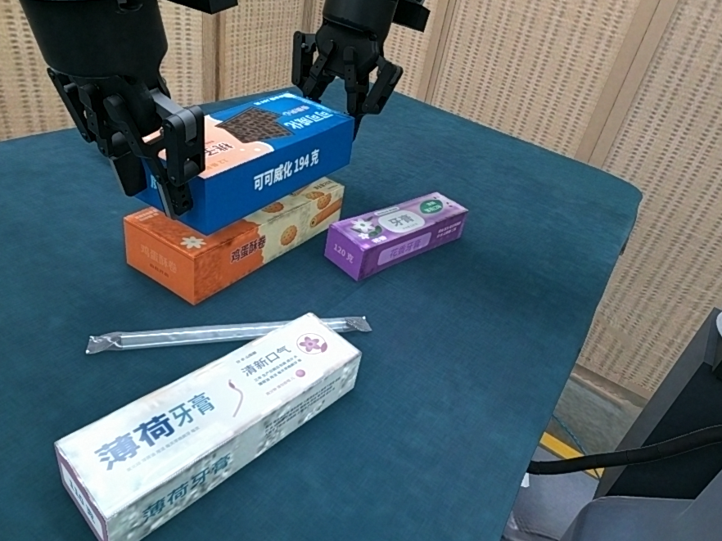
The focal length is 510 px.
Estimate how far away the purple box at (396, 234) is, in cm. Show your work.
Actual size: about 6.6 cm
Edge pixels: (387, 207), (405, 259)
Size in the image = sqrt((405 - 387)^2 + (259 - 207)^2) = 55 px
Depth = focal length * actual size / size in the image = 510 * 6.6 / 55 = 61.2 cm
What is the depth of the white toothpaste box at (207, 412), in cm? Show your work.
Actual size: about 7.1 cm
Edge pixels: (183, 376), (243, 466)
Size in the image = sqrt((243 - 183)^2 + (466 - 376)^2) = 108 px
Depth = focal length * actual size / size in the image = 510 * 7.1 / 108 = 33.5 cm
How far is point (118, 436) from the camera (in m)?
0.298
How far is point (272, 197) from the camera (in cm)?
48.1
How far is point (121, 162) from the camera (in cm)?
40.7
